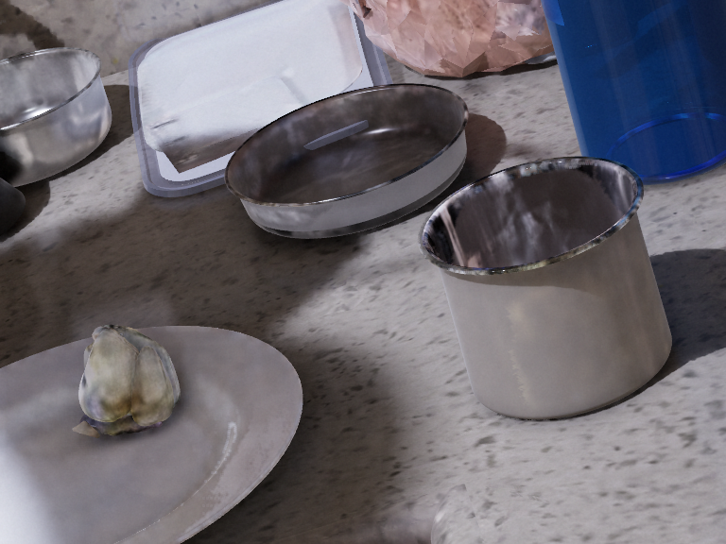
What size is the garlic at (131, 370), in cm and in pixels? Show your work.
Real size ≈ 4.7 cm
Edge pixels: (122, 433), (138, 332)
Size in the image = √((138 − 122)² + (433 − 332)²) = 102 px
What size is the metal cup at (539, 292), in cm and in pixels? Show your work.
Real size ≈ 8.9 cm
Edge pixels: (453, 321), (649, 256)
Size in the image = √((649 − 453)² + (321 − 256)²) = 206 px
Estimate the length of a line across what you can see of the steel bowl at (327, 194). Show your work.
Real size ≈ 12.7 cm
Edge pixels: (240, 199), (466, 123)
Size in the image = √((466 − 240)² + (199 − 123)²) = 238 px
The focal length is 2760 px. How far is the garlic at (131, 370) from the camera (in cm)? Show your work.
Distance from the camera = focal length × real size / size in the image = 2760 × 4.7 / 102 = 127.2 cm
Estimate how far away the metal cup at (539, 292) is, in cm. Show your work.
Distance from the camera = focal length × real size / size in the image = 2760 × 8.9 / 206 = 119.2 cm
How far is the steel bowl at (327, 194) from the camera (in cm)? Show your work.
Distance from the camera = focal length × real size / size in the image = 2760 × 12.7 / 238 = 147.3 cm
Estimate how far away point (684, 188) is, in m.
1.358
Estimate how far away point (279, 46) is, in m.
1.631
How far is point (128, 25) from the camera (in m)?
1.695
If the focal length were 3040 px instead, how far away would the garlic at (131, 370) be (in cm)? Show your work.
Distance from the camera = focal length × real size / size in the image = 3040 × 4.7 / 102 = 140.1 cm
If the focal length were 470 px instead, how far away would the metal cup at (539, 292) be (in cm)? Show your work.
Distance from the camera = focal length × real size / size in the image = 470 × 8.9 / 206 = 20.3 cm
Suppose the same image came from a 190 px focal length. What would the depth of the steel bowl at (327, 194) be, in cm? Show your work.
Distance from the camera = focal length × real size / size in the image = 190 × 12.7 / 238 = 10.1 cm
